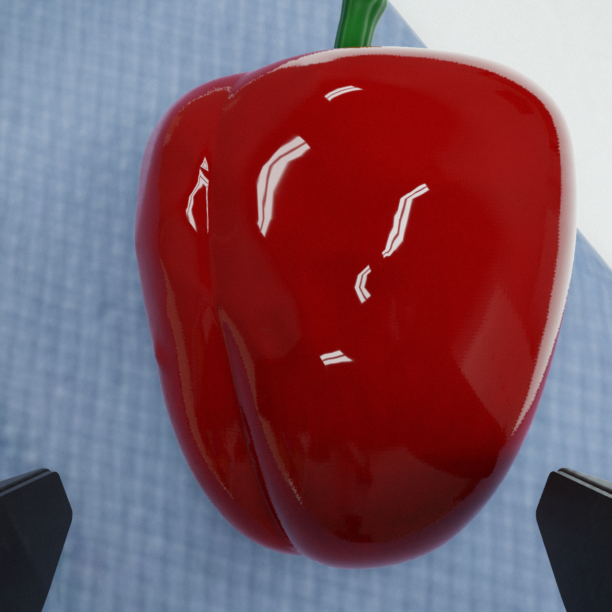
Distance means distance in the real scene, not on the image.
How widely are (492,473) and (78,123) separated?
0.423 feet

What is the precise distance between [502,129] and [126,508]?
11.6 centimetres

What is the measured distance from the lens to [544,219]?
0.093 metres

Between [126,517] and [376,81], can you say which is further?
[126,517]

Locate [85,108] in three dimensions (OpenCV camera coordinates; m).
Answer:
(-0.056, -0.050, 0.164)

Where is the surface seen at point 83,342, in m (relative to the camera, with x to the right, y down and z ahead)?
(-0.053, 0.009, 0.156)

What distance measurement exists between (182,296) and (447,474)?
0.157ft

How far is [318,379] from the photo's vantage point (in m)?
0.090

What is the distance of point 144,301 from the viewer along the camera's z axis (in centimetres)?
11.1

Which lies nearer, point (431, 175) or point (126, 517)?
point (431, 175)

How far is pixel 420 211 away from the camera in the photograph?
3.34 inches

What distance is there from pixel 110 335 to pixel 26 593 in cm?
7.6

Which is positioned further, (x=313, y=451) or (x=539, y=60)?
(x=539, y=60)

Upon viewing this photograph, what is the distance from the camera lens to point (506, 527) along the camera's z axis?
0.148 m

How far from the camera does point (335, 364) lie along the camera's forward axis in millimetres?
88

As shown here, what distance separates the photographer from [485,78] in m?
0.091

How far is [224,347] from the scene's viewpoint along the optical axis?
0.324ft
